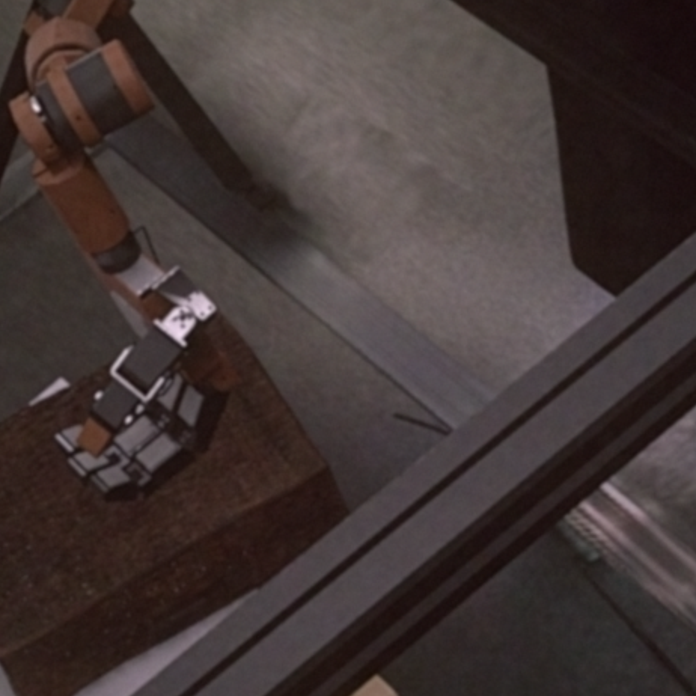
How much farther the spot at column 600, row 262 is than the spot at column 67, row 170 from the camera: 1.30 m.
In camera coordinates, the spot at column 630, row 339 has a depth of 0.88 m.
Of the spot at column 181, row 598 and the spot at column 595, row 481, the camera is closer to the spot at column 595, row 481.
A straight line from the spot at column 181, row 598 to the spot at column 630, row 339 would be 1.46 m long.
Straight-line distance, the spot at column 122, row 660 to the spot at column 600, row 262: 1.18 m.
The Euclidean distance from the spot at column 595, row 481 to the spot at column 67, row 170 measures 1.14 m.
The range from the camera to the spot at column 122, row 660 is 2.31 m.
